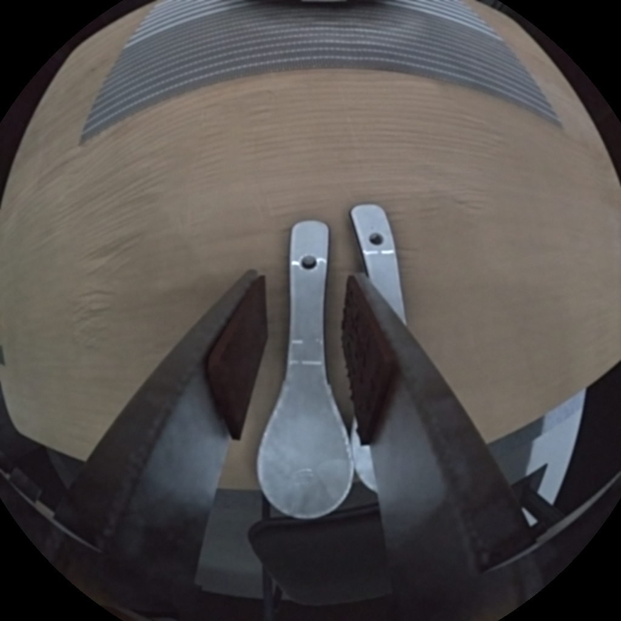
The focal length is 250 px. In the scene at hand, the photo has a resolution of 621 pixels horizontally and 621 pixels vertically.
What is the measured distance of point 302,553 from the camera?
28.0 centimetres

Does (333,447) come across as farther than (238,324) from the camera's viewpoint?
Yes

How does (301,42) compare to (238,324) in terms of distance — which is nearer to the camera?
(238,324)

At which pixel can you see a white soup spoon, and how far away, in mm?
(308, 457), 108 mm

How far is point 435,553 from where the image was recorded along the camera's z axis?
16 mm

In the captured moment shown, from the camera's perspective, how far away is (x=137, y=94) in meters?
0.10

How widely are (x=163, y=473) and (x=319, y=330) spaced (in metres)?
0.08

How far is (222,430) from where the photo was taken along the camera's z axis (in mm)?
46

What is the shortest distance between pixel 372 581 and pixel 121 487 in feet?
2.03

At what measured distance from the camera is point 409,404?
0.03 metres

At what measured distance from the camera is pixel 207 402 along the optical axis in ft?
0.13

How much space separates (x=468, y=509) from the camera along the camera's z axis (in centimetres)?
1.5

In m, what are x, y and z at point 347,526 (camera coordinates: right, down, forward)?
(0.059, 0.345, 0.291)

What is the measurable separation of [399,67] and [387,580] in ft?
2.50

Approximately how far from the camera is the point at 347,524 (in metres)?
0.29

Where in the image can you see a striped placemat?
[242, 51]

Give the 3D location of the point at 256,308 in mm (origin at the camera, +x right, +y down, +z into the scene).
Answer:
(-15, 0, 70)

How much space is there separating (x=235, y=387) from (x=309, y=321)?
0.05 metres

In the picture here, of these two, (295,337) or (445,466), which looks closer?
(445,466)
